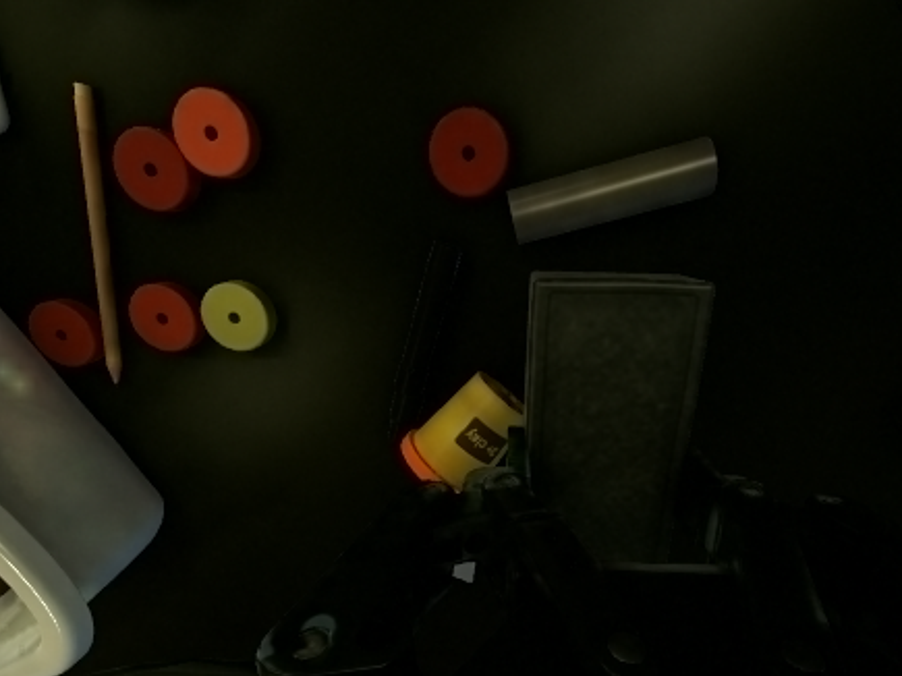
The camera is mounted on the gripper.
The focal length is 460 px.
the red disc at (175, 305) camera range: 24.6 cm
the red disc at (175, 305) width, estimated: 3.8 cm
